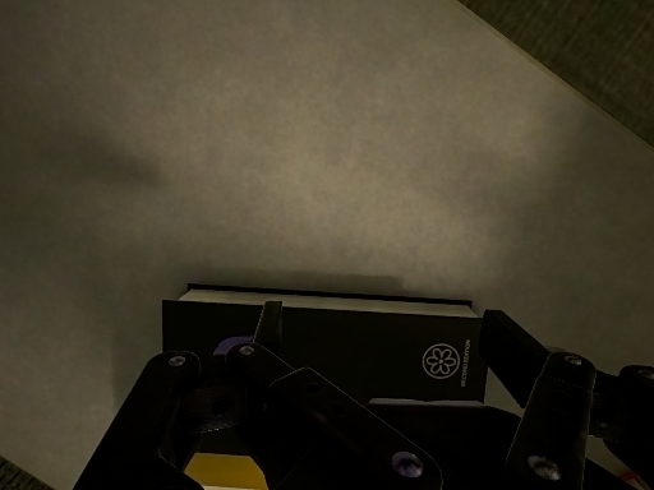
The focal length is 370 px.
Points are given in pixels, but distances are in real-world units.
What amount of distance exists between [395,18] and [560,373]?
276 mm

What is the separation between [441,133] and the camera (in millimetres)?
293

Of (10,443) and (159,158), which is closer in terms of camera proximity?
(159,158)

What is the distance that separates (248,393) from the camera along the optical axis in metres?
0.106

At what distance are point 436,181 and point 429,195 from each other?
0.012 metres

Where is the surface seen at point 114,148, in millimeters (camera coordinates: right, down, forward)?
(-175, -80, 301)

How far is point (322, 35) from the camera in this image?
285mm

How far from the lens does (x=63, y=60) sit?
0.293m

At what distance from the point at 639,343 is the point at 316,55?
1.185 ft

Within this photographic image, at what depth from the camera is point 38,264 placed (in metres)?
0.316

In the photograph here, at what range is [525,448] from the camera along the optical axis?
0.072 metres

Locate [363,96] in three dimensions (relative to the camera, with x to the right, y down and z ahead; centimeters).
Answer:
(2.9, -11.8, 29.0)

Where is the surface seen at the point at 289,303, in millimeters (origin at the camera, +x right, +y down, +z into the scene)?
(-30, 46, 291)

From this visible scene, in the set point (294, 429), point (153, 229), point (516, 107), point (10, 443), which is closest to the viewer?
point (294, 429)

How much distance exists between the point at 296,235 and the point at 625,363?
302mm

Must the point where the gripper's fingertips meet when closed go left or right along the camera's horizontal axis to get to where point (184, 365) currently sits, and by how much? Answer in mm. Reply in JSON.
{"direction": "left", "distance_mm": 63}

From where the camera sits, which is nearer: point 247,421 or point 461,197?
point 247,421

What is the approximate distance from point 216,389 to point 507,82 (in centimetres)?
30.3

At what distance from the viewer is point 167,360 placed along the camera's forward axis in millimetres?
101

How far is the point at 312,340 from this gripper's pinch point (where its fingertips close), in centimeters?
11.2

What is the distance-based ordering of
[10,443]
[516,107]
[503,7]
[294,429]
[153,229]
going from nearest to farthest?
[294,429], [516,107], [153,229], [10,443], [503,7]

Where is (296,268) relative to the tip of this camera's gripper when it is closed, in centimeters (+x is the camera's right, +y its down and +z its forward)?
(-4.9, -1.1, 14.2)

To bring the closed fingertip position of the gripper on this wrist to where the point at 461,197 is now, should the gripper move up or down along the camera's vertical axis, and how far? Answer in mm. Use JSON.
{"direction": "up", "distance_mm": 70}

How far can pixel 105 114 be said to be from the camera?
298 mm

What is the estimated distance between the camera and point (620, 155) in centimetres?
29.1

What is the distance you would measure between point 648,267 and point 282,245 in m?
0.304

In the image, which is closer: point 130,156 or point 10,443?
point 130,156
